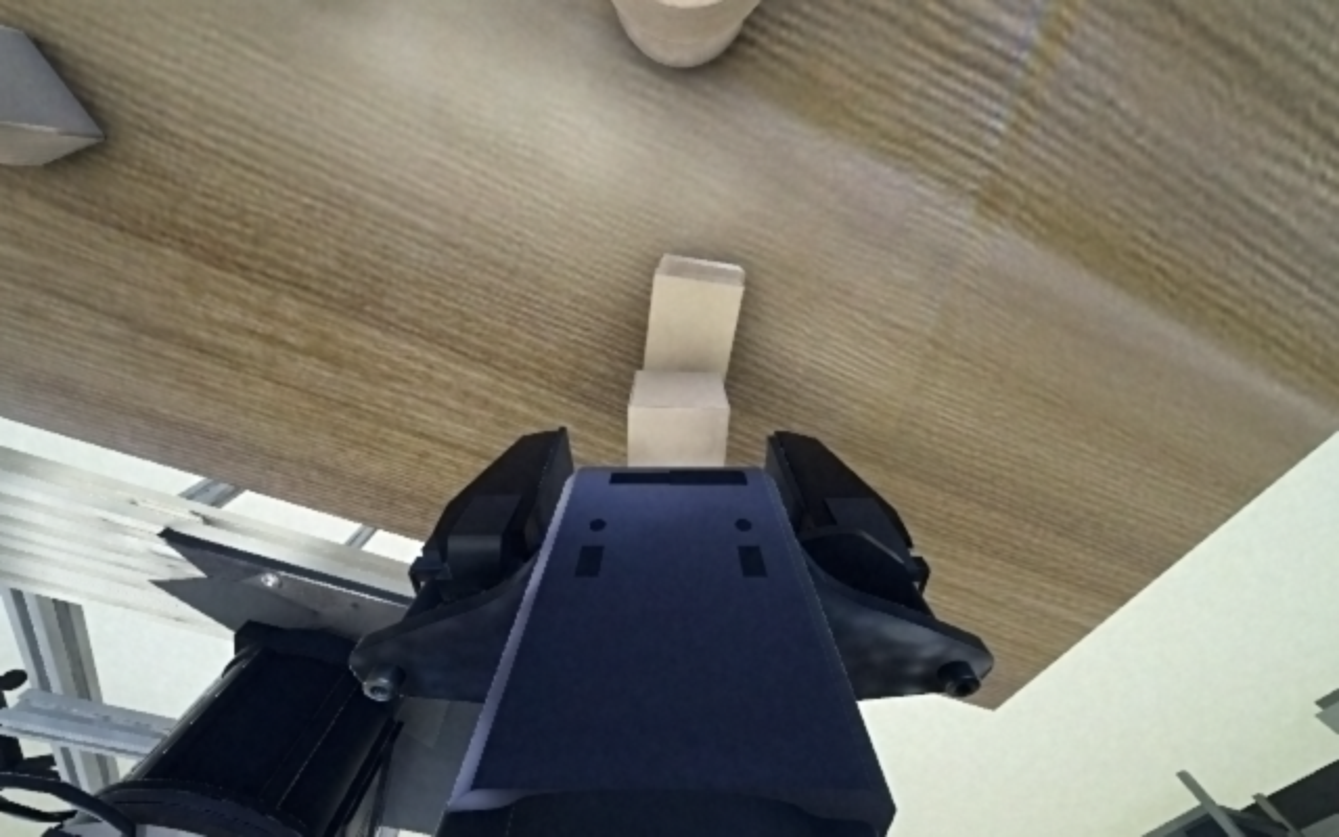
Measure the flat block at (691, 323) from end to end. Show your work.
Physical span ≈ 3.3 cm
Endpoints: (684, 372), (700, 274)
Span in the image = √((700 − 684)² + (372 − 274)²) = 99 px
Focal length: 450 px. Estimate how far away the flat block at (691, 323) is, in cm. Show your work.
Depth = focal length × physical span / span in the image = 450 × 3.3 / 99 = 15.0 cm
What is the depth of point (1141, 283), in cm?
17.2
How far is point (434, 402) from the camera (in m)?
0.20
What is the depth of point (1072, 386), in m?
0.19
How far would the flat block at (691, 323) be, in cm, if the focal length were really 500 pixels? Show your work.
Depth = focal length × physical span / span in the image = 500 × 3.3 / 99 = 16.7 cm
